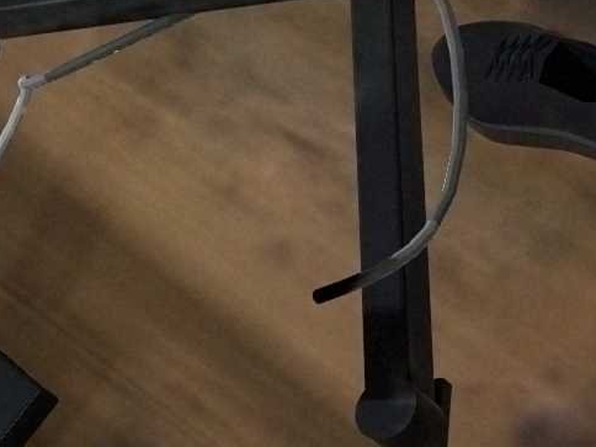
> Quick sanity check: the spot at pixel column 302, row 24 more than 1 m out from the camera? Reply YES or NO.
YES.
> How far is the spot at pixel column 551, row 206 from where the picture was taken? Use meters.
Somewhere near 2.59 m.
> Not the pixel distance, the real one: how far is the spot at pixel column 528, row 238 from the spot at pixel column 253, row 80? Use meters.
I'd say 0.33 m.
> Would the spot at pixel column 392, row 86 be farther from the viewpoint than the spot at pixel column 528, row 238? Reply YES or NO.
NO.
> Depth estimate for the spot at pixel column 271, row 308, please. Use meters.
Close to 2.68 m.
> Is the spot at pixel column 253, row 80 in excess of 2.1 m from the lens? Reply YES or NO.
YES.
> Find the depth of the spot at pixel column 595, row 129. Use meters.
It's 2.52 m away.
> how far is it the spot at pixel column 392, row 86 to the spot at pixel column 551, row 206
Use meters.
About 1.23 m apart.
